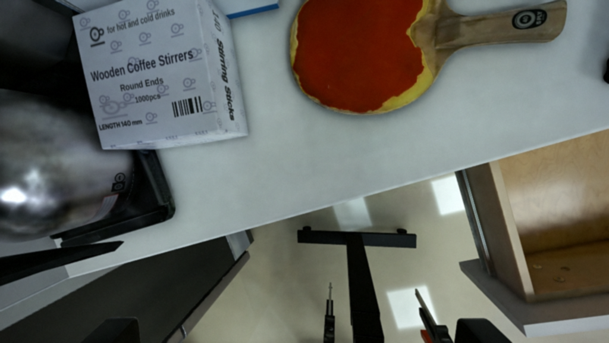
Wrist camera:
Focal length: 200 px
The actual distance between point 167,134 and point 370,330 is close to 61.2 cm.
In this image, point 401,246 is behind point 167,134 by roughly 80.3 cm.
The real-world distance between point 6,76 and the red ping pong paddle seen at 366,48 is approximately 43.0 cm.
The red ping pong paddle seen at 366,48 is at a depth of 21.9 cm.
